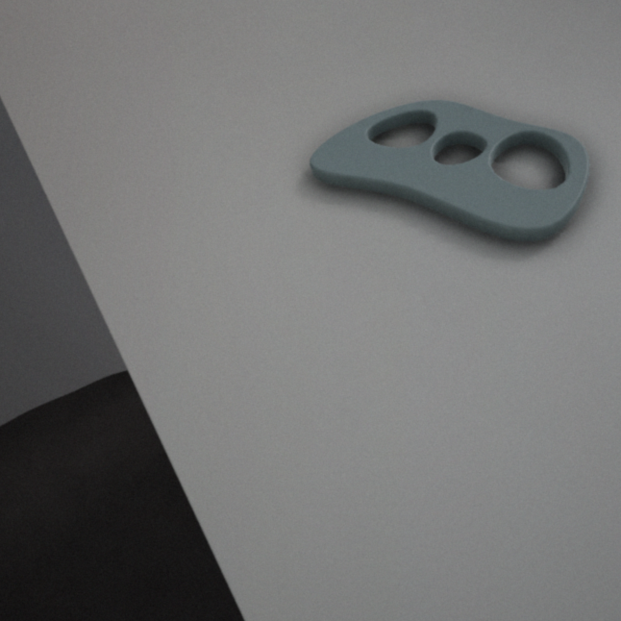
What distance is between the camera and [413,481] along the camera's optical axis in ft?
0.550

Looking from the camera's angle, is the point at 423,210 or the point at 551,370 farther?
the point at 423,210

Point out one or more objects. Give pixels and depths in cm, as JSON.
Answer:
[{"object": "curved grey-blue slab", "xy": [346, 155], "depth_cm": 24.2}]

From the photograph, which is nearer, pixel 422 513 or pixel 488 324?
pixel 422 513

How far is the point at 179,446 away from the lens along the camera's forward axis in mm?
188

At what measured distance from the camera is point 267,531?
0.549 ft

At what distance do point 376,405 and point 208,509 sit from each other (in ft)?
0.195

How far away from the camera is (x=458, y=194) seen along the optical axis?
218mm

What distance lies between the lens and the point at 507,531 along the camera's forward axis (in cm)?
15.5

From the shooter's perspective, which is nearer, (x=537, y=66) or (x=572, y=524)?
(x=572, y=524)

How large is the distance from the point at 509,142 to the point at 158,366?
16.3 centimetres

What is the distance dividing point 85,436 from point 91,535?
18.5cm

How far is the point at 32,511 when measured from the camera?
1.011m

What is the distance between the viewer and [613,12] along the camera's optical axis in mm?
279

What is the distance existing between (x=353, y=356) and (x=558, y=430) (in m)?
0.067

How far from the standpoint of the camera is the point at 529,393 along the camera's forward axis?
17.6 cm

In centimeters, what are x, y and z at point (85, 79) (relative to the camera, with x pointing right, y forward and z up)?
(-13.0, 33.4, 13.3)

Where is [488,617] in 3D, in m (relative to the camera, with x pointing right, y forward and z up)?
(0.044, 0.145, -0.076)
